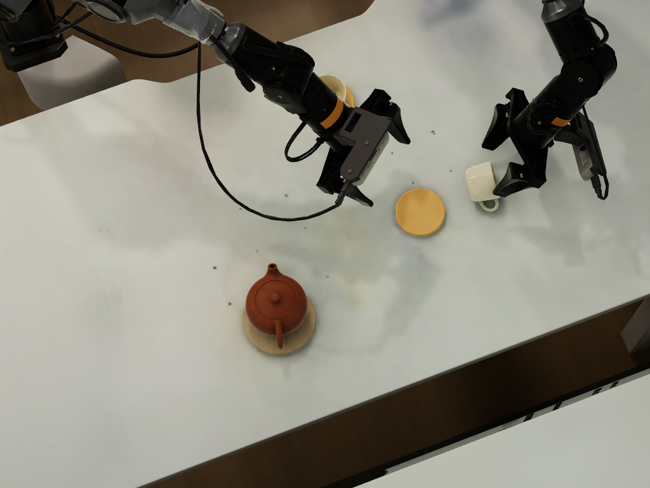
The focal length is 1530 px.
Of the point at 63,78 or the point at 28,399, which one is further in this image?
the point at 63,78

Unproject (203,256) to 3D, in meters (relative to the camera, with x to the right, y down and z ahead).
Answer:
(-0.178, 0.018, 2.231)

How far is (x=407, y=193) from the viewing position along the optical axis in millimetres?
2246

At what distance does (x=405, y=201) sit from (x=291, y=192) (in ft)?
0.56

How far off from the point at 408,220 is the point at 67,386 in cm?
54.7

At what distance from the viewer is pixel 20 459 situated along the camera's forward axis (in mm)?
2146

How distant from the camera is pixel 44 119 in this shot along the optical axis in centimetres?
229.9

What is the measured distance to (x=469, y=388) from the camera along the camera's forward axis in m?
2.93

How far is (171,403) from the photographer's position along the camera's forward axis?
2.17 metres

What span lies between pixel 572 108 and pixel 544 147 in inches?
3.76

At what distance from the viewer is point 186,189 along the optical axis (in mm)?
2262

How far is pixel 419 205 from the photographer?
224.2cm

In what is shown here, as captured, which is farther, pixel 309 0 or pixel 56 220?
pixel 309 0

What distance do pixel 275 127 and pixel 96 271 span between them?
1.125ft

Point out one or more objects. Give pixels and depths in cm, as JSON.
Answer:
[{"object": "teapot lid", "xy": [276, 293], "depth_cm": 212.4}, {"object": "brown teapot", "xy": [287, 325], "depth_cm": 213.6}, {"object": "wooden coaster", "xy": [419, 207], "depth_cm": 224.1}]

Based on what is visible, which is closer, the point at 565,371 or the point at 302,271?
the point at 302,271

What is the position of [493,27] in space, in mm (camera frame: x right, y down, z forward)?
(258, -331, 2333)

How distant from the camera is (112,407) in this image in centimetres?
216.6
